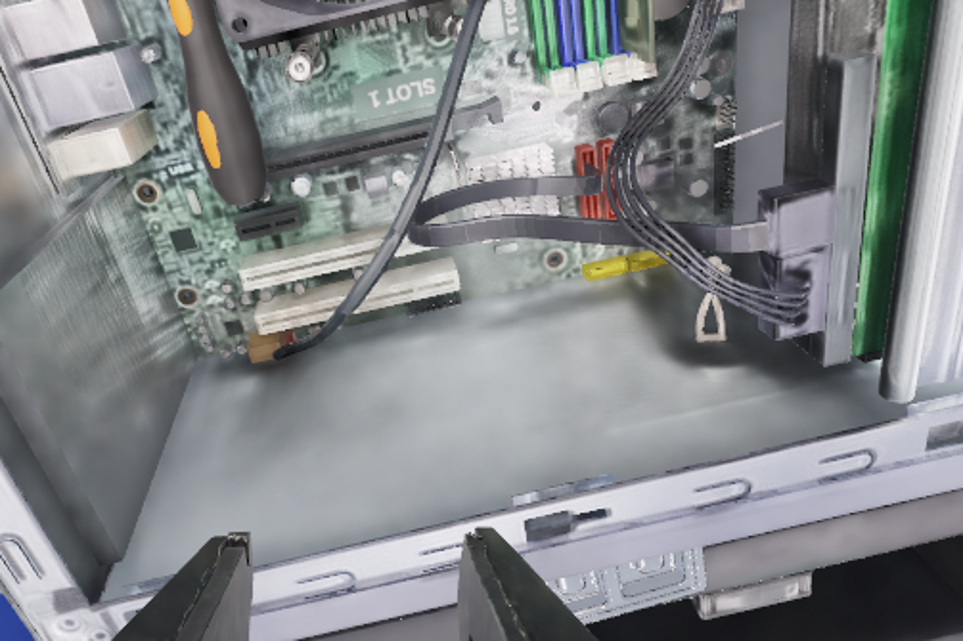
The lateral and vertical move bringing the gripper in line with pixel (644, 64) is 9.9 centimetres to the right and 5.2 centimetres up.
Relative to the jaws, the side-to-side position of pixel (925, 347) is 13.7 centimetres to the right.
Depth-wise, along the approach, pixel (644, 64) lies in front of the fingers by 17.0 centimetres.
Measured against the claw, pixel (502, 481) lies right.
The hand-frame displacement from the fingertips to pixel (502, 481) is 3.9 centimetres to the right, 5.0 centimetres down and 7.7 centimetres forward.
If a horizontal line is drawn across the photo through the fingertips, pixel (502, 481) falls above it.
